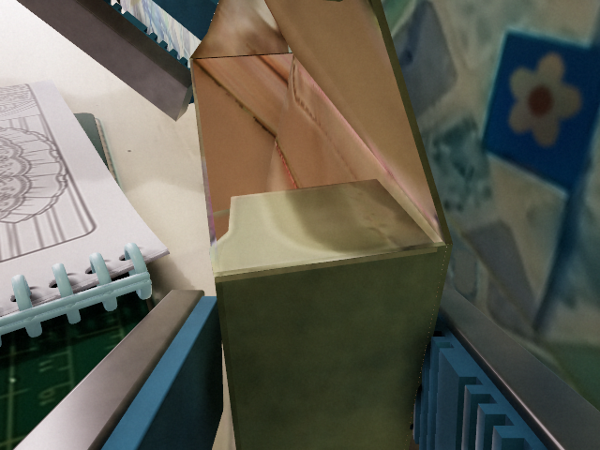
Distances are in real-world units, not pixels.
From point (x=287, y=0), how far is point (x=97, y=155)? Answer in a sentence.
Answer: Between point (x=287, y=0) and point (x=97, y=155), the distance is 5.8 inches.
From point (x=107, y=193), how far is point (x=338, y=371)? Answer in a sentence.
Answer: The actual distance between point (x=107, y=193) and point (x=338, y=371) is close to 5.3 inches.
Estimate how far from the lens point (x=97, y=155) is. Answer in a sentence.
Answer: The camera is separated from point (x=97, y=155) by 8.0 inches.
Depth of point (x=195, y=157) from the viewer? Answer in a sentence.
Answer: The picture puts point (x=195, y=157) at a depth of 8.8 inches.
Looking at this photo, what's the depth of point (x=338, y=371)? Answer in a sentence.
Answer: The picture puts point (x=338, y=371) at a depth of 2.7 inches.
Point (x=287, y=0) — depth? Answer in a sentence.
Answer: The scene depth at point (x=287, y=0) is 3.3 inches.
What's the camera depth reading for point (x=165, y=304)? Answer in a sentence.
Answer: The range from the camera to point (x=165, y=304) is 3.0 inches.
